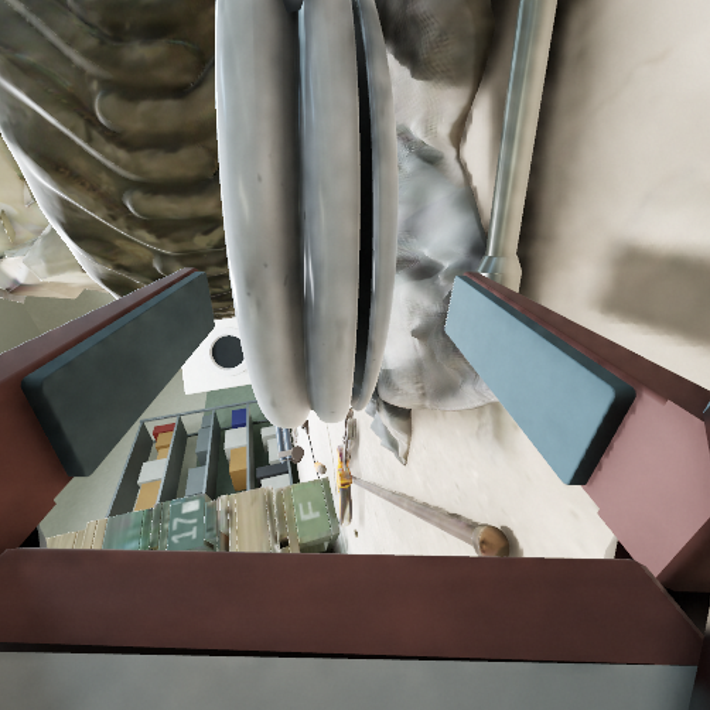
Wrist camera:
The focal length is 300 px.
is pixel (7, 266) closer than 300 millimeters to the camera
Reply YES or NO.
NO

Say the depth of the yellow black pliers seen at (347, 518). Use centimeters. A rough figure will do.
49 centimeters

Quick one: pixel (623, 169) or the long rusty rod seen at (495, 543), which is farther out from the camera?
the long rusty rod seen at (495, 543)

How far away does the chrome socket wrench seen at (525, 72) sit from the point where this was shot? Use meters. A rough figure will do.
0.09 meters

